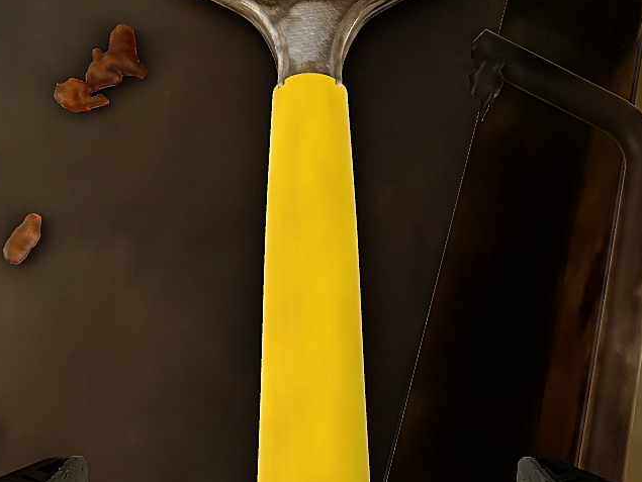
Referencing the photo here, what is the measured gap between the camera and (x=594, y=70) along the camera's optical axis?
0.970 ft

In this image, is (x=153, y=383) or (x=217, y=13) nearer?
(x=153, y=383)

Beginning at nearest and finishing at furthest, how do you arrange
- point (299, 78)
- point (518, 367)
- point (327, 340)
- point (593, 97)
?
1. point (327, 340)
2. point (299, 78)
3. point (593, 97)
4. point (518, 367)

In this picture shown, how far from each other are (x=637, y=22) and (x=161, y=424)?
9.25 inches

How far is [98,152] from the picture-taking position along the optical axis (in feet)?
0.702

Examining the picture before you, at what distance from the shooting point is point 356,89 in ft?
0.726

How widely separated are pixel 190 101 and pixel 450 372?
0.143m

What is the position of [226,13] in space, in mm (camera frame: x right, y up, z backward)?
(-34, 81, -228)

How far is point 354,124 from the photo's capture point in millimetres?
218

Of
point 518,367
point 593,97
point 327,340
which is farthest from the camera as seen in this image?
point 518,367

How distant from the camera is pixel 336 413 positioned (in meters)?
0.162

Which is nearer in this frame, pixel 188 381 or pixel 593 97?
pixel 188 381

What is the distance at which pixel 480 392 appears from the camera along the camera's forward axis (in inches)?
10.24

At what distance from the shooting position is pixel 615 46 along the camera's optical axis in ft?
0.927

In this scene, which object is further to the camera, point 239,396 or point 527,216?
point 527,216

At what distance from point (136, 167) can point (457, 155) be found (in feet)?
0.347

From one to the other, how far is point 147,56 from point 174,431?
12.4 centimetres

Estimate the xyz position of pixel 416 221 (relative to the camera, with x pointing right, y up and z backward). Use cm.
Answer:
(3.0, 0.6, -21.0)

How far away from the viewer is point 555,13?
30.3 centimetres

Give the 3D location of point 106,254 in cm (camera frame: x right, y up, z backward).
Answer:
(-6.7, -0.4, -20.6)

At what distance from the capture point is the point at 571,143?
286mm

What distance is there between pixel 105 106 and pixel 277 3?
0.223 feet

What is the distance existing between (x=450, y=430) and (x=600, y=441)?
0.225ft
